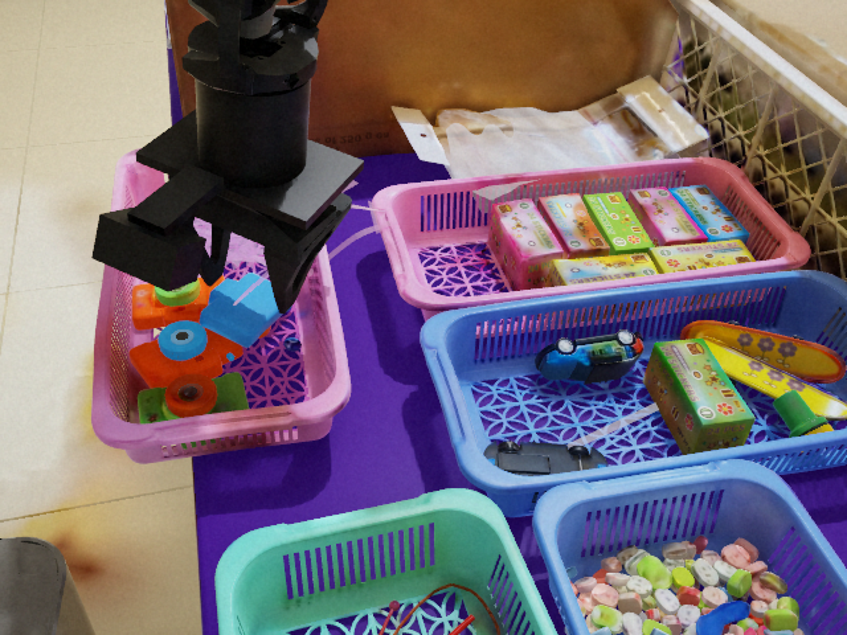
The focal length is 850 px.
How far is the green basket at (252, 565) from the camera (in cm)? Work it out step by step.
Physical size ≈ 13.4 cm
Opposite edges: (218, 561), (523, 561)
Size in the image = 523 − 218 = 305 px
Depth = focal length × physical size ÷ size in the image = 850 × 13.4 ÷ 305 = 37.3 cm
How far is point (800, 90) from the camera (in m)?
0.548
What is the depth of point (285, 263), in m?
0.452
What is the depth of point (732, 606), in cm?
40.2
